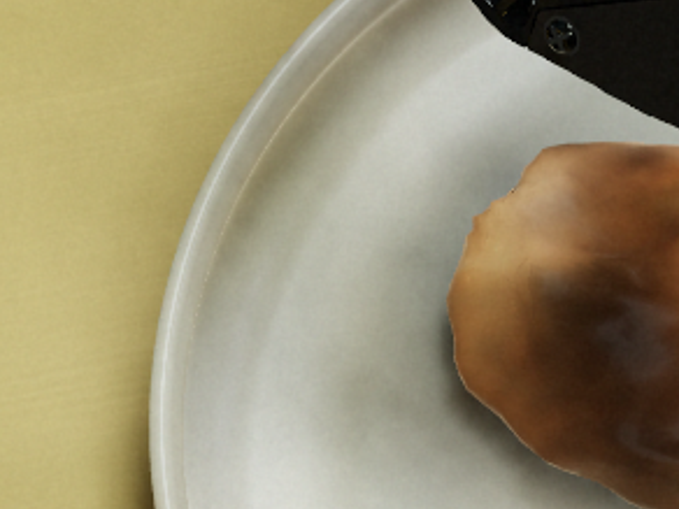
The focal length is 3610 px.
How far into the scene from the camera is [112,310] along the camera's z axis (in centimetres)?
59.9

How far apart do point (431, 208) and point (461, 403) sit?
0.036 meters

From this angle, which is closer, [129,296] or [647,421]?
[647,421]

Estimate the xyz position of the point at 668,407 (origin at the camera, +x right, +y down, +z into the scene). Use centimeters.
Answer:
(5.1, 2.4, 56.0)

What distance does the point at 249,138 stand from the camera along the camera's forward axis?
1.877ft

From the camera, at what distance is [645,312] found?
1.844ft

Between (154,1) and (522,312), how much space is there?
9.7cm

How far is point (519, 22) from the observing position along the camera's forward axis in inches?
18.59

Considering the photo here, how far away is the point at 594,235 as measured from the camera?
1.885 feet

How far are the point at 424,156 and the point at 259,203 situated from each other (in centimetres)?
3.0

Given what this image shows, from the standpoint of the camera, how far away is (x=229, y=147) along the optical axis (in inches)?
22.45

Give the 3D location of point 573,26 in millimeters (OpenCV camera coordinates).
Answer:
(30, -29, 464)

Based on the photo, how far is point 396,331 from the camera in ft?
1.929

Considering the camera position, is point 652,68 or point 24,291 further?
point 24,291

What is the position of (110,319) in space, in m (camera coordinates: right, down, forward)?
(-0.038, 0.011, 0.598)

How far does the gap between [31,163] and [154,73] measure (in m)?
0.027

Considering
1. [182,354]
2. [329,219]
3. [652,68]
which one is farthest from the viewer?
[329,219]

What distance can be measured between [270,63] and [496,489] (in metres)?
0.089

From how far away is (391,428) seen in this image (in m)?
0.581

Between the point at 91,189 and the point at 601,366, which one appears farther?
the point at 91,189

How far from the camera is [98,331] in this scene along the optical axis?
1.959ft

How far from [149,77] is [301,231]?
43 mm

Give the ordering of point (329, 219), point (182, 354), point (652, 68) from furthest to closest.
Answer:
1. point (329, 219)
2. point (182, 354)
3. point (652, 68)
